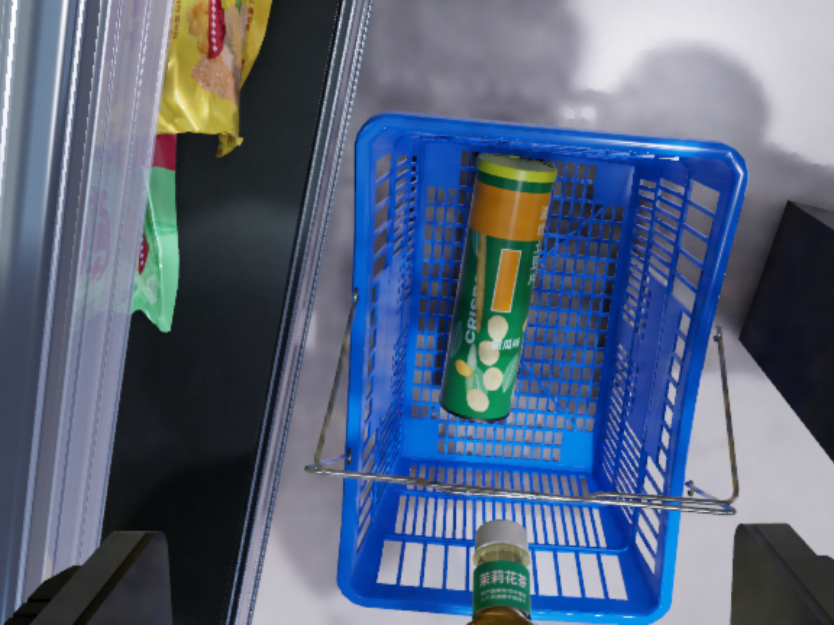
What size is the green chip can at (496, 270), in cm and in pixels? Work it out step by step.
Actual size: about 22.2 cm
Edges: (469, 420), (514, 179)
Size in the image = sqrt((514 - 469)^2 + (420 - 179)^2) = 245 px
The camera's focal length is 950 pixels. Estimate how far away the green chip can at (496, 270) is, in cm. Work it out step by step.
Distance from the camera = focal length * actual size / size in the image = 950 * 22.2 / 245 = 86.1 cm
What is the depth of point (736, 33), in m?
0.829
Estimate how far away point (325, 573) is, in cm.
100.4
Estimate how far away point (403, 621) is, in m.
1.022
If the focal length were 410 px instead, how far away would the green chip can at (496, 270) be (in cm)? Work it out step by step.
Distance from the camera = focal length * actual size / size in the image = 410 * 22.2 / 245 = 37.2 cm
